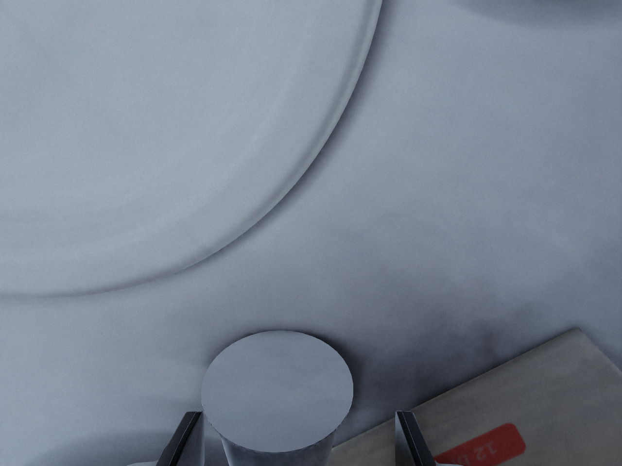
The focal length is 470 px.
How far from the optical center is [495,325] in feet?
0.599

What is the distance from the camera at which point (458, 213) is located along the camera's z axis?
164 millimetres

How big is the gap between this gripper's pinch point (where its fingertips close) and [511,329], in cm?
9.0

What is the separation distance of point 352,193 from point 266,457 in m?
0.088

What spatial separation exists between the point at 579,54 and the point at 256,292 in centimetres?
13.2

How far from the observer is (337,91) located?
0.130 m

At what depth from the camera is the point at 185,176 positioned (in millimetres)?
148

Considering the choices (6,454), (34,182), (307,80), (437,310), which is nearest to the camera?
(307,80)

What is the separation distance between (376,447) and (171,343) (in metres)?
0.092

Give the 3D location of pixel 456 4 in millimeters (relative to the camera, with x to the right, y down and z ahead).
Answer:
(43, -67, 138)

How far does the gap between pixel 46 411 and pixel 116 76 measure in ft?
0.464

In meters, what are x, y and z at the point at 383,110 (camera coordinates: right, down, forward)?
(0.023, -0.039, 0.149)

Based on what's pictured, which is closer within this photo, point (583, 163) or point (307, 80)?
point (307, 80)

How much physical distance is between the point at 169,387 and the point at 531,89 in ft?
0.565

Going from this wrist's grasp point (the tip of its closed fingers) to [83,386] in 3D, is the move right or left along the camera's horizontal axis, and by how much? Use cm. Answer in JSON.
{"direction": "left", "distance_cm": 8.8}

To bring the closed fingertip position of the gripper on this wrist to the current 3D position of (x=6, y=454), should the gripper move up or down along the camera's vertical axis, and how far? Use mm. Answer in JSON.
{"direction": "down", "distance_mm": 23}

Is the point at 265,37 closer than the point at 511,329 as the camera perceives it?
Yes

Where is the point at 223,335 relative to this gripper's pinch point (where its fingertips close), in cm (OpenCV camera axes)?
(-3.0, -3.3, 0.6)

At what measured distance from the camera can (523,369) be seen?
0.181 m

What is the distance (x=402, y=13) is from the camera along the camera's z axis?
0.454ft

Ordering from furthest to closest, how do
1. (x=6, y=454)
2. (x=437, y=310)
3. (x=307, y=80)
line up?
(x=6, y=454) → (x=437, y=310) → (x=307, y=80)

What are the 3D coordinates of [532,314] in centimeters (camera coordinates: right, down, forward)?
(8.5, 3.1, 18.1)

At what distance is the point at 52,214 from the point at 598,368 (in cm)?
19.3

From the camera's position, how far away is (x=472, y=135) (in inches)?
6.03

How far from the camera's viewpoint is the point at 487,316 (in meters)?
0.181

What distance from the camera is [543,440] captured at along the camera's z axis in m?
0.155
